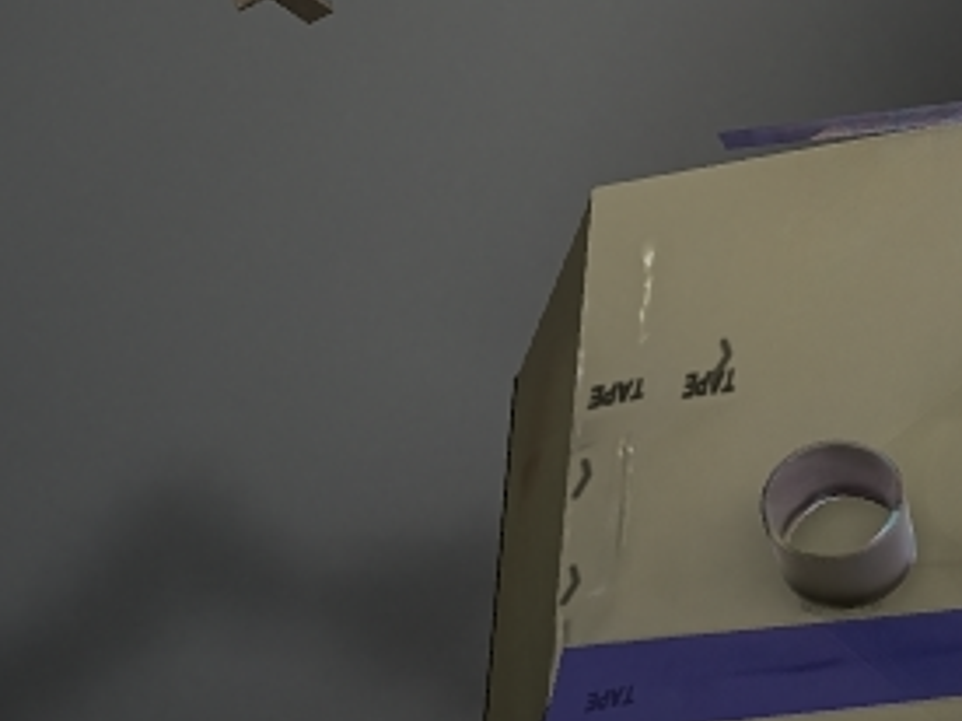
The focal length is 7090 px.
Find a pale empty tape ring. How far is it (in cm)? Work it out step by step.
Location: (872, 572)
Edge pixels: (820, 441), (856, 608)
Size in pixels = √((856 - 820)² + (608 - 441)²) = 171 px
Real size ≈ 10.2 cm
Distance from the camera = focal length · real size / size in pixels = 7090 · 10.2 / 171 = 422.9 cm
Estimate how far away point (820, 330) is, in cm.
435.5
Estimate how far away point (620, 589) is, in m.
4.274
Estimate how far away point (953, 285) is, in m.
4.352
